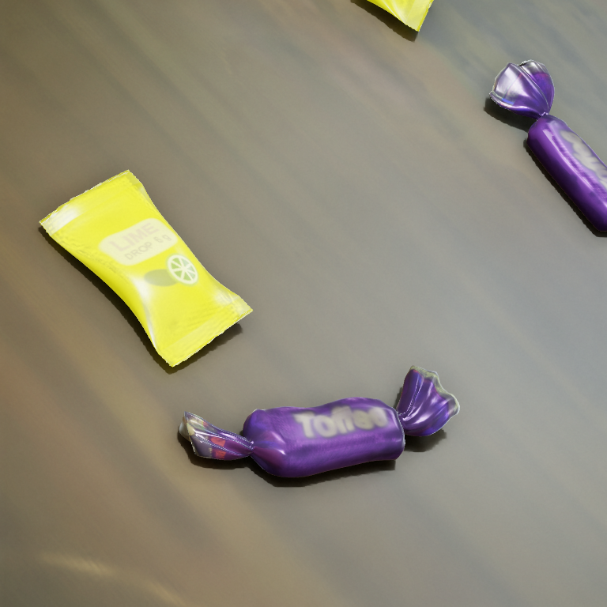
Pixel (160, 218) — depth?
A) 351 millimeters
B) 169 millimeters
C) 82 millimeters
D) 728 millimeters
D)
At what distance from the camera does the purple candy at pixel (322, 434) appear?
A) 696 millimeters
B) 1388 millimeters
A)
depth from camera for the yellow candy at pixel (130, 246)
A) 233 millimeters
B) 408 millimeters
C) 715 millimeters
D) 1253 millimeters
C)
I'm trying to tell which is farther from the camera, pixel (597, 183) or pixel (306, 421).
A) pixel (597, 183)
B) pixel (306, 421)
A)
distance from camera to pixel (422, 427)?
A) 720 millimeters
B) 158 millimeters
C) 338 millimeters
A)
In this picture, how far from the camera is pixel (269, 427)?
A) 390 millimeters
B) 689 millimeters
B)
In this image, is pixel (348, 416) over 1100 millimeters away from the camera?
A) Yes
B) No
B)
